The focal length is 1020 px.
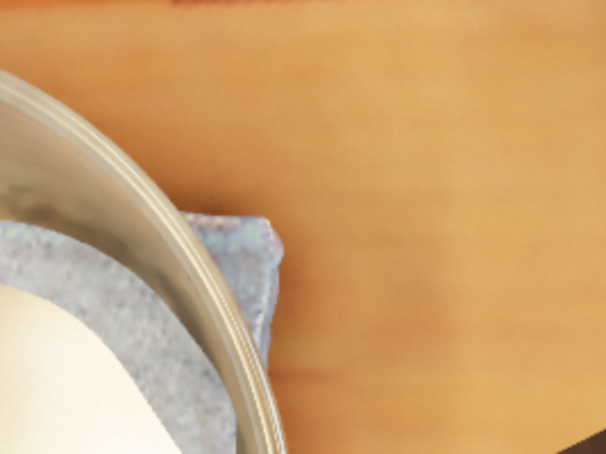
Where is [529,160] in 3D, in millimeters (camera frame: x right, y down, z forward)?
(33, -10, 153)

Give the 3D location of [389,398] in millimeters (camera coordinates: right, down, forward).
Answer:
(13, 26, 153)

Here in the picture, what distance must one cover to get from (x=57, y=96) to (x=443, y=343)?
73mm

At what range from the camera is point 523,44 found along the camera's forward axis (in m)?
0.155

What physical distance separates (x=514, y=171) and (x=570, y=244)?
1.3 centimetres

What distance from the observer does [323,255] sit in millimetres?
156

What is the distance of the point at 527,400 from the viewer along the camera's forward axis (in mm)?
150

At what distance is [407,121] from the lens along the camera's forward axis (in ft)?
0.513

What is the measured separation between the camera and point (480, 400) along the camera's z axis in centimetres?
15.1

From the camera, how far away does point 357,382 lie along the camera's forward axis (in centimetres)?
15.4

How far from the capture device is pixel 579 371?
14.9cm

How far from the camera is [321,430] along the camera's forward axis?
0.504ft

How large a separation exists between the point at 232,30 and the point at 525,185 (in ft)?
0.168

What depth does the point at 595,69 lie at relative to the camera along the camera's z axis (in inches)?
6.02

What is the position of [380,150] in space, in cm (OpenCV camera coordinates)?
(1.2, -1.2, 15.7)
